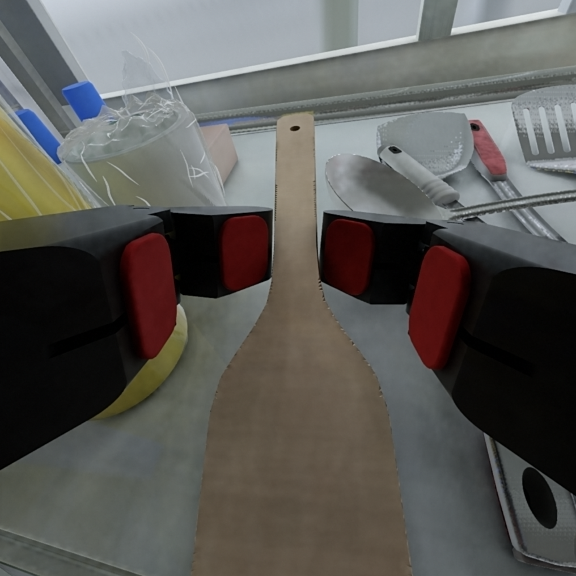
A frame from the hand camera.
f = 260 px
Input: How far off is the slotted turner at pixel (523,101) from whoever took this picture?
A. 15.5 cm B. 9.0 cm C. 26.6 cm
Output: C
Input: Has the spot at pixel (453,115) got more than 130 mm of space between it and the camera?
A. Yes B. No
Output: A
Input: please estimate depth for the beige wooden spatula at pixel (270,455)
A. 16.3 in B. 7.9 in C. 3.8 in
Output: C
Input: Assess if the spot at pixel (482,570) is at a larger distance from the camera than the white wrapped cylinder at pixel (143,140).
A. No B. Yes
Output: A
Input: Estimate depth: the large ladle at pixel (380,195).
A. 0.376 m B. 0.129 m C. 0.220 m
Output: C
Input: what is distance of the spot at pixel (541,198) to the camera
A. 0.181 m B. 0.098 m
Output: A
